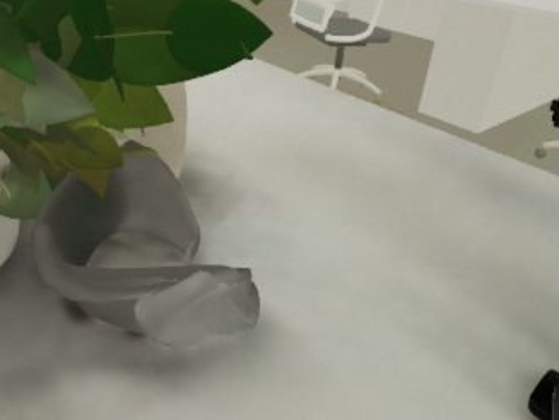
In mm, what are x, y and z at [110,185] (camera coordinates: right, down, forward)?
(-122, -19, 329)

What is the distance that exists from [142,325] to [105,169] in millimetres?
109

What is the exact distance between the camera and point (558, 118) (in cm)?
20.7

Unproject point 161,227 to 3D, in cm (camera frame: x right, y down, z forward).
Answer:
(-9.2, 1.2, 35.9)

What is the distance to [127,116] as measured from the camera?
292 millimetres

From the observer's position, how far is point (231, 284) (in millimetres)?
234

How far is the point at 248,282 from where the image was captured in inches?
9.78

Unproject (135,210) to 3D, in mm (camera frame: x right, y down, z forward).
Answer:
(-109, -1, 347)

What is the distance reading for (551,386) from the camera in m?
0.277

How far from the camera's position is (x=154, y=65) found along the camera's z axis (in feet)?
0.847

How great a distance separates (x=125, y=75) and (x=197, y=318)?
0.140 m

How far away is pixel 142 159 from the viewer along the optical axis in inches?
13.31

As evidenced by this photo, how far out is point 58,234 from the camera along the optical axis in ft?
0.963

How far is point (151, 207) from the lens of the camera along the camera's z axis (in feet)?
1.163
